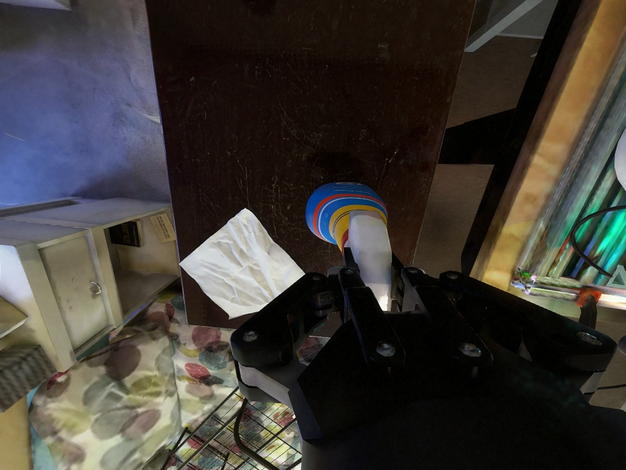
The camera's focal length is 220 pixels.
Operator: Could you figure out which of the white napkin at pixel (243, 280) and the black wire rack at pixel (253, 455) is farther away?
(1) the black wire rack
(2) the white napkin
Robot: (1)
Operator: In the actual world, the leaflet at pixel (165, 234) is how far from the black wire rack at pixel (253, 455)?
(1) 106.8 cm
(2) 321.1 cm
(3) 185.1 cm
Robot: (1)
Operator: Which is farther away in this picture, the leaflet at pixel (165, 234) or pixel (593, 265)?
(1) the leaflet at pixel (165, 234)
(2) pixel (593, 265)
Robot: (1)
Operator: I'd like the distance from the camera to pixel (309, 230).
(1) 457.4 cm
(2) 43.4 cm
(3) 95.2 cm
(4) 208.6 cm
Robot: (2)
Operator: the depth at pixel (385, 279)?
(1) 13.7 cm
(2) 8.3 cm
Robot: (1)
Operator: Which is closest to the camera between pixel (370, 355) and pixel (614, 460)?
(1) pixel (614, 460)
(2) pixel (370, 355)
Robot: (1)
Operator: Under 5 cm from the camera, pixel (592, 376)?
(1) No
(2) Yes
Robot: (1)
